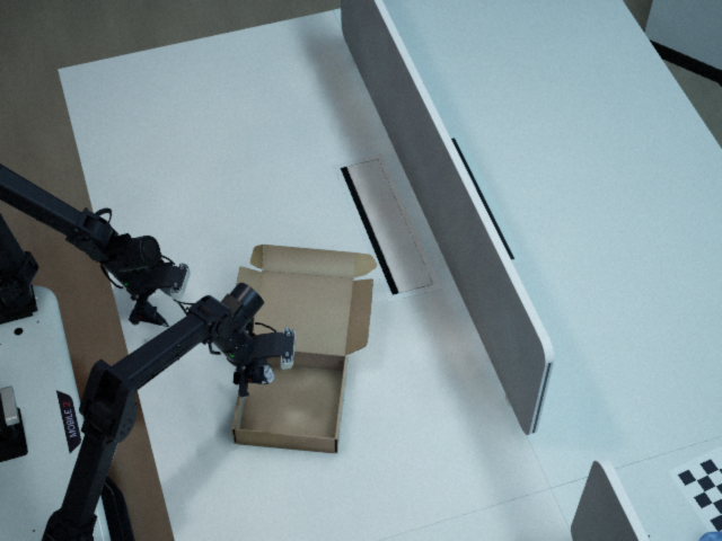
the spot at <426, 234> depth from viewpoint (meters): 2.62
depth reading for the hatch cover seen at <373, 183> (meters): 2.71
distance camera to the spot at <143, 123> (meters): 2.81
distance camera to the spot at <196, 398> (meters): 2.38
